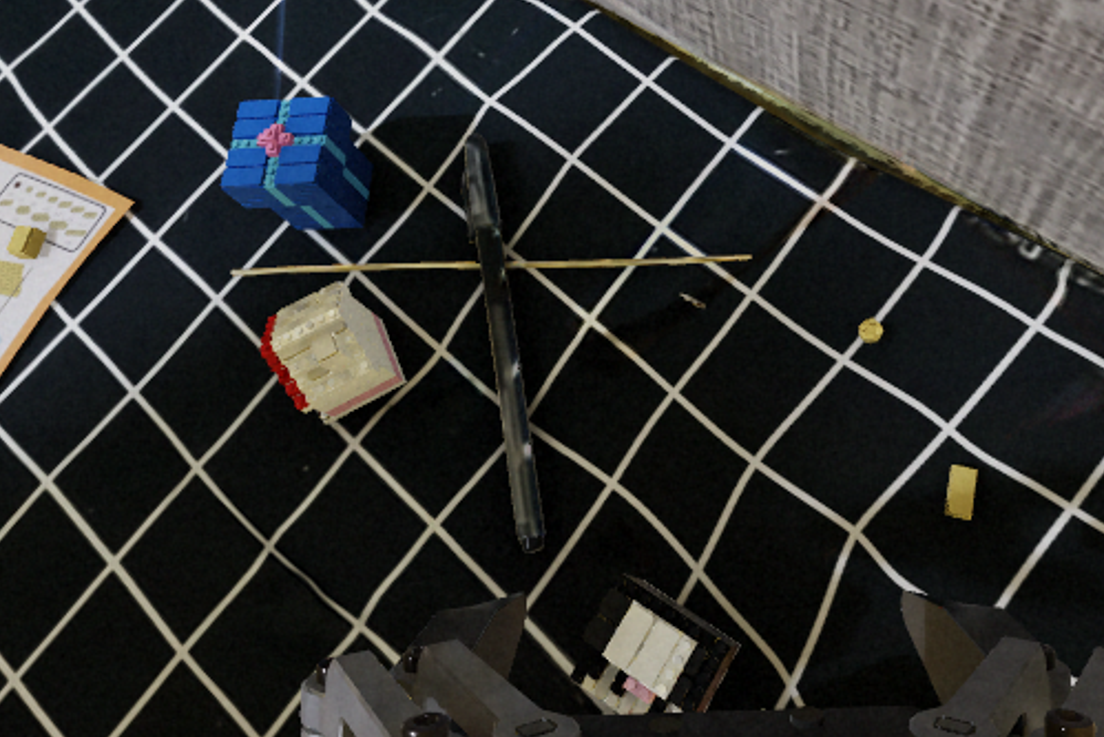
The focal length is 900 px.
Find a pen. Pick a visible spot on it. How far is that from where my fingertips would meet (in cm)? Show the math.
Where the fingertips would meet: at (713, 595), depth ≈ 22.2 cm
Pen: at (492, 244), depth ≈ 32.9 cm
Forward = object depth - fingertip depth = 32.9 - 22.2 = 10.7 cm
Right of the fingertips ≈ -7.6 cm
Down from the fingertips ≈ -8.5 cm
Straight-line distance = √(forward² + right² + down²) = √(10.7² + (-7.6)² + (-8.5)²) = 15.6 cm
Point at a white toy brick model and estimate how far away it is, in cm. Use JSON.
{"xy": [352, 350], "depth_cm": 29.5}
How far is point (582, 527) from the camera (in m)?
0.298
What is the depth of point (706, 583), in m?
0.286
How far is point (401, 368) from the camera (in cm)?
32.8
